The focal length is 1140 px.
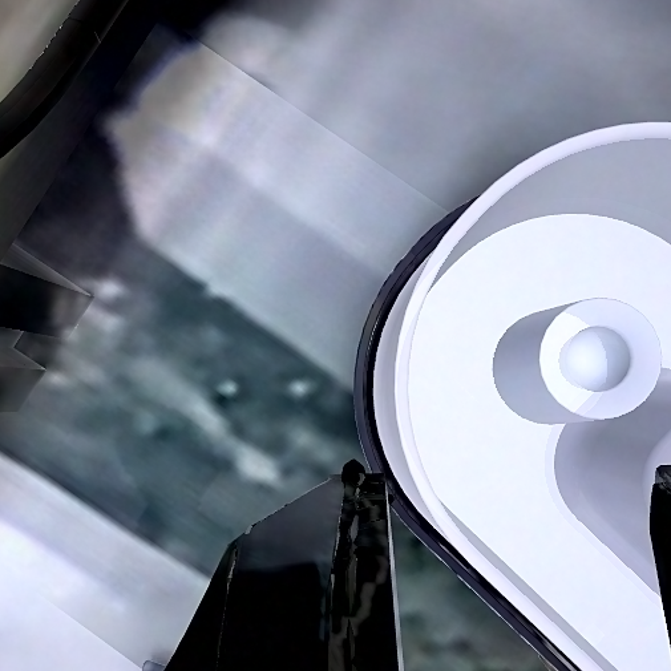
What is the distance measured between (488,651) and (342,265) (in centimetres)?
9.3

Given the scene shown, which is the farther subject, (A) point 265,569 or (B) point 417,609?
(B) point 417,609

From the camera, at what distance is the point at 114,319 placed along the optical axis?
26.2cm

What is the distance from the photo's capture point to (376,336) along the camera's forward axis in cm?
25.3

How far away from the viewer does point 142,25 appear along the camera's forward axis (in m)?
0.17

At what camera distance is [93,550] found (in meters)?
0.26

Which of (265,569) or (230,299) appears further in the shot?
(230,299)

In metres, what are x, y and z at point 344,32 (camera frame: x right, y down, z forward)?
(0.002, -0.069, 0.263)

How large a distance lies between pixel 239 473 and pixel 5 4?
0.13 metres

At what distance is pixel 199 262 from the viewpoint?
0.26m

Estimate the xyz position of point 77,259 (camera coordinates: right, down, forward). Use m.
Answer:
(-0.059, -0.017, 0.263)

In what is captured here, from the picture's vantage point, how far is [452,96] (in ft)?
0.86

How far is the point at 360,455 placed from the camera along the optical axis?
10.15 inches

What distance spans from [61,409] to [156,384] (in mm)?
23

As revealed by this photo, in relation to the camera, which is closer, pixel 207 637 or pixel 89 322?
pixel 207 637

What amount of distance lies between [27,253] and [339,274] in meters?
0.07

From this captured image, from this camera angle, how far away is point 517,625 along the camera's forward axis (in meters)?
0.22

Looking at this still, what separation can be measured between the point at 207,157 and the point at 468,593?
0.377 ft

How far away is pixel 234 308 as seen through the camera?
261mm

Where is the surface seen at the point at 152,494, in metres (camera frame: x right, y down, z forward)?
(-0.042, 0.036, 0.259)

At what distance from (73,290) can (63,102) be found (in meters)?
0.09
